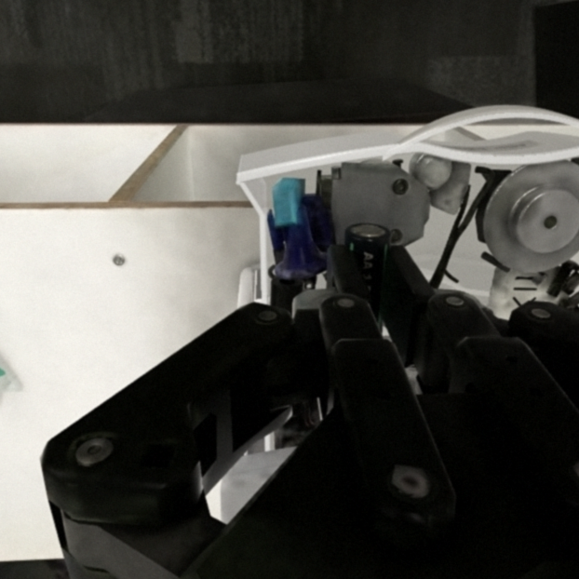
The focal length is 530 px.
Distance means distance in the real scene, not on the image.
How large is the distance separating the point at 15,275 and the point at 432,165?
0.265 metres

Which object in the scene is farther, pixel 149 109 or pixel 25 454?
pixel 149 109

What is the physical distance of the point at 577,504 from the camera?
0.068 meters

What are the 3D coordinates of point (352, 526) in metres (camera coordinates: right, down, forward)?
(0.008, 0.031, 0.071)

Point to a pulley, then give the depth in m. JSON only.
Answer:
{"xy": [519, 216], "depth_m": 0.191}

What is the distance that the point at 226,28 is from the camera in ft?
3.373

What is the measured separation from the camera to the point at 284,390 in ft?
0.391

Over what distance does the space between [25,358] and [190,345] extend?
29.8cm

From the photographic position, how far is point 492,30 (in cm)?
104.5

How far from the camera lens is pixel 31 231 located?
31.9cm

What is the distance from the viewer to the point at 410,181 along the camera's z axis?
184 millimetres

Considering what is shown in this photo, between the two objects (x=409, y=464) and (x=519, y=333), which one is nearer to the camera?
(x=409, y=464)

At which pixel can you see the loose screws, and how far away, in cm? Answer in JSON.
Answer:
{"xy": [568, 285], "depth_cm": 21.4}

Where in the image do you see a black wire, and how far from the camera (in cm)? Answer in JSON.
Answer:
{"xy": [475, 206], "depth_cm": 19.8}

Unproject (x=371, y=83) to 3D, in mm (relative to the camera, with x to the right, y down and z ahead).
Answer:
(151, -377, 960)

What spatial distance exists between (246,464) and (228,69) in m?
1.018

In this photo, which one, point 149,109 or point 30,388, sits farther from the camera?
point 149,109

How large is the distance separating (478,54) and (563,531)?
1171 millimetres

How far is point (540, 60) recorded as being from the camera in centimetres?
105.1

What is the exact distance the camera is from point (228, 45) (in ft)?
3.417
